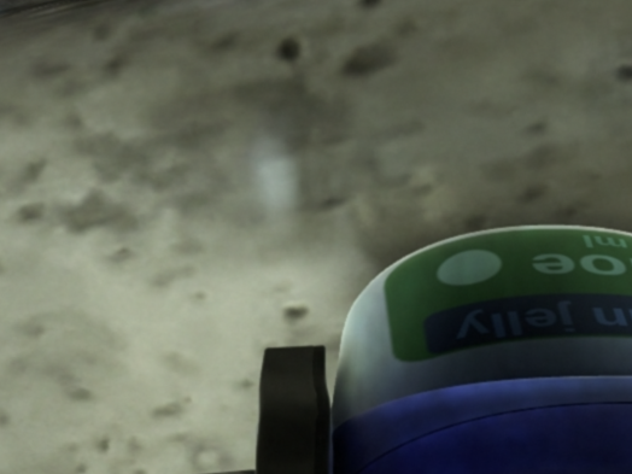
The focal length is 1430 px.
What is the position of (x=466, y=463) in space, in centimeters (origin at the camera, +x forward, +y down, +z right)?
(13.1, 2.1, 1.4)

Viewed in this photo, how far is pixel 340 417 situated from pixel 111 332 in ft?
0.204

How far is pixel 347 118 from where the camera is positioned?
18.9cm

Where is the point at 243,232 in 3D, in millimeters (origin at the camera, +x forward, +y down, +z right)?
(196, -1, -10)

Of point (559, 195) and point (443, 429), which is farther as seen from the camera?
point (559, 195)

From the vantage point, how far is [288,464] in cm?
13.6

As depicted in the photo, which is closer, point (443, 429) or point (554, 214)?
point (443, 429)

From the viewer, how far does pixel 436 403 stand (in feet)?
0.462

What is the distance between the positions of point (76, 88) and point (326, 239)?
3.9 cm

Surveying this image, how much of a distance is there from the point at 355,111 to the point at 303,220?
1.7cm

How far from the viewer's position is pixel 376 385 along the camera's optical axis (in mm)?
150

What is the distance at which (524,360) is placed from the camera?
0.146 metres

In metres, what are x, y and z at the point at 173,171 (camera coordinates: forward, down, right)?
(0.193, -0.009, -0.019)

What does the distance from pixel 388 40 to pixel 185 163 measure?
32 mm

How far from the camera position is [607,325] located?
15.1cm

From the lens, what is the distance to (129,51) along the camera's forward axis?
18.7cm

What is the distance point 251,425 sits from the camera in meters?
0.210

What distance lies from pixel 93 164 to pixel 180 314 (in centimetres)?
2.5

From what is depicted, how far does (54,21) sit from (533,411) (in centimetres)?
8.9

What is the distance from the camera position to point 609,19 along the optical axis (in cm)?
18.2
